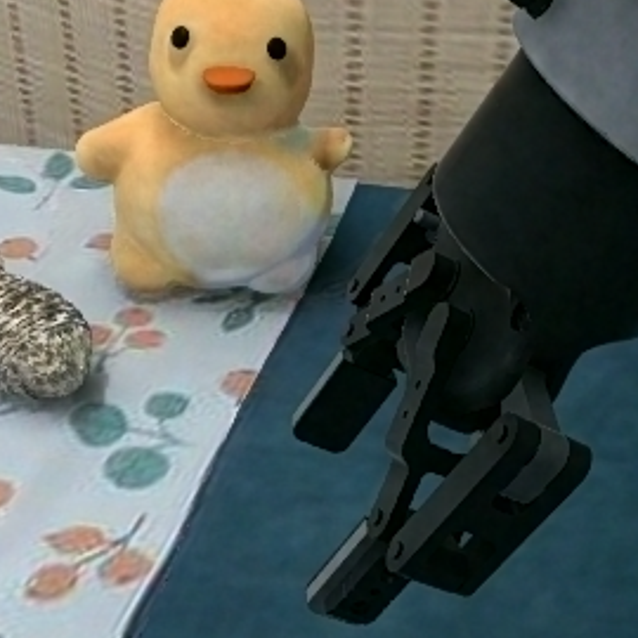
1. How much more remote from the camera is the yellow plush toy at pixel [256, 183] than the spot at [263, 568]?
132 millimeters
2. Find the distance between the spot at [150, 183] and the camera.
678 millimeters
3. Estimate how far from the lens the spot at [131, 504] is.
570 millimeters
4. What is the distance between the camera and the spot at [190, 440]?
608 millimeters
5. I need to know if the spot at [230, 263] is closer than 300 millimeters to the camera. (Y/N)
N
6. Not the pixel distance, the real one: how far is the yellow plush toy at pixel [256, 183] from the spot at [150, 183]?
59 millimeters
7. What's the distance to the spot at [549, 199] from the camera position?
294 millimeters
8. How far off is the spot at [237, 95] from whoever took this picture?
653 millimeters
